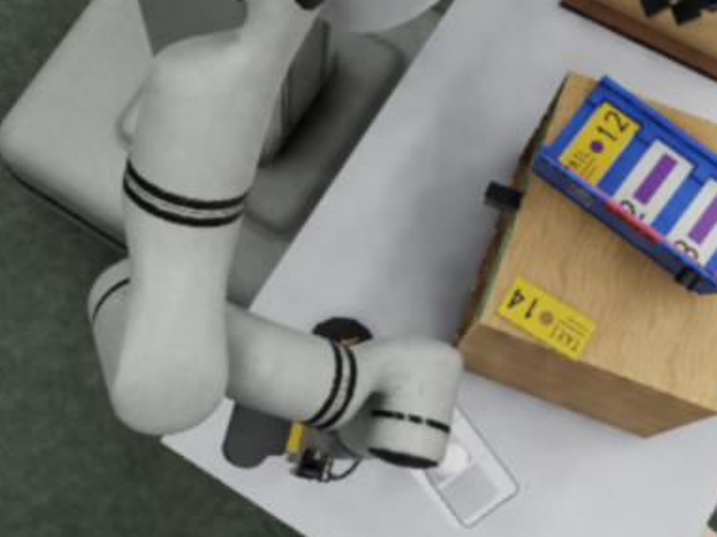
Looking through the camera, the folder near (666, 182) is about 104.2 cm away.
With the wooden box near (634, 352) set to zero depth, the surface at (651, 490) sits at 19.3 cm.
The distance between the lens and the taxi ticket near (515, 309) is 100.8 cm.
